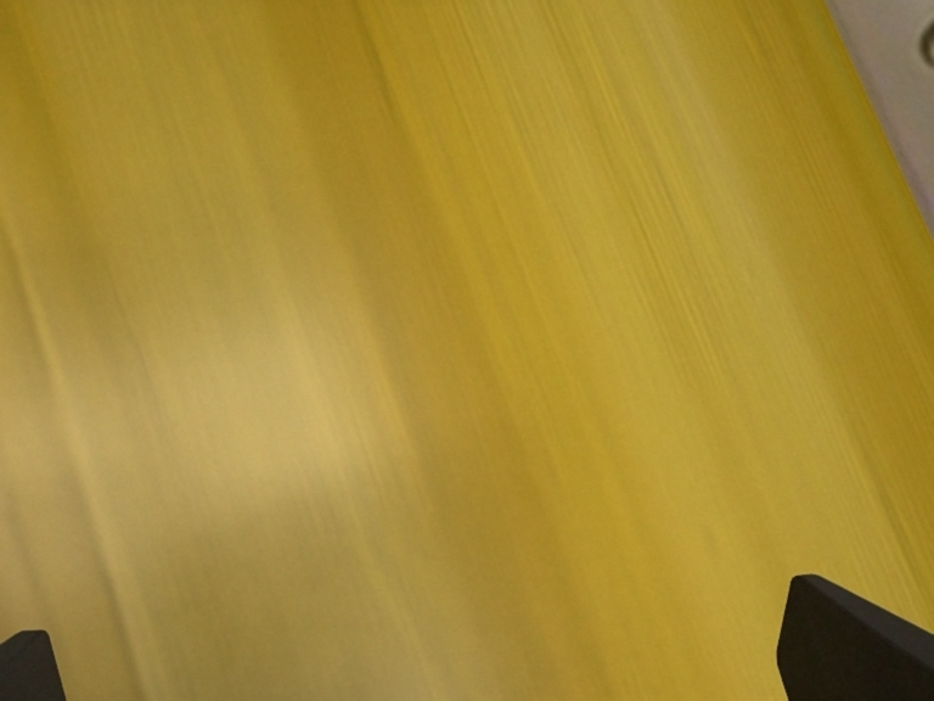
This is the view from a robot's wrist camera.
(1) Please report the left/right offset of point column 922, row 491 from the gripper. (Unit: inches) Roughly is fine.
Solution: right by 7in
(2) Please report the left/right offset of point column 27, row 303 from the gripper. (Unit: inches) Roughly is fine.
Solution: left by 3in
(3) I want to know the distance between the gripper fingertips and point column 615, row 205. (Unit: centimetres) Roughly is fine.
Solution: 19cm
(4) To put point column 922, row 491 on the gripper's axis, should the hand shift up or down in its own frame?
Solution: down
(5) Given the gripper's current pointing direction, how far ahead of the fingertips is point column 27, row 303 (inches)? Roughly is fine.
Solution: 5in
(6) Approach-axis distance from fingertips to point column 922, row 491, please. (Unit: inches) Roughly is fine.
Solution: 6in
